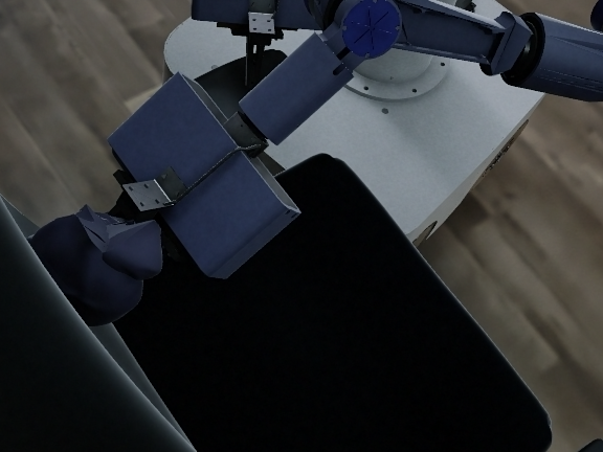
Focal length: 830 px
For this image, determine the depth of point <131, 369>.
A) 29 inches B) 48 inches
=> A) 29 inches
Find the depth of point <442, 190>.
A) 54 inches B) 30 inches C) 178 inches D) 98 inches
=> A) 54 inches
Between point <131, 369> and point <203, 260>, what's the distance?
A) 3 inches B) 7 inches C) 4 inches D) 11 inches
=> B) 7 inches
How far is point <115, 368> from me, looking through this camera?
A) 11 inches B) 20 inches
=> A) 11 inches
Depth check: is point <203, 260> in front of point <64, 28> from the camera's point of view?
A) Yes B) No
=> A) Yes
